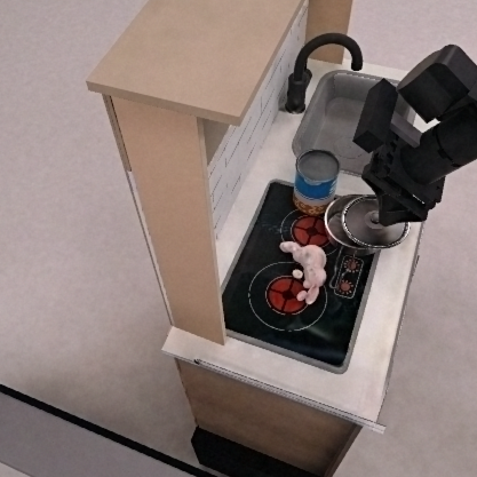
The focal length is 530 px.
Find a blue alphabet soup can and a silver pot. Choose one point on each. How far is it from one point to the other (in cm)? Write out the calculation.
Blue alphabet soup can: at (302, 191), depth ≈ 78.0 cm
Silver pot: at (335, 212), depth ≈ 81.0 cm
Gap across the image ≈ 6.3 cm
Depth gap = 81.0 − 78.0 = 3.0 cm
Total distance = √(gap across the image² + depth gap²) = √(6.3² + 3.0²) = 7.0 cm
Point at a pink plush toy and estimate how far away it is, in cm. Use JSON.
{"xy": [311, 257], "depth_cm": 73.6}
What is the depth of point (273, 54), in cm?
37.2
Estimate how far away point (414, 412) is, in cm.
129.8
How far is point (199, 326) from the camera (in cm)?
68.3
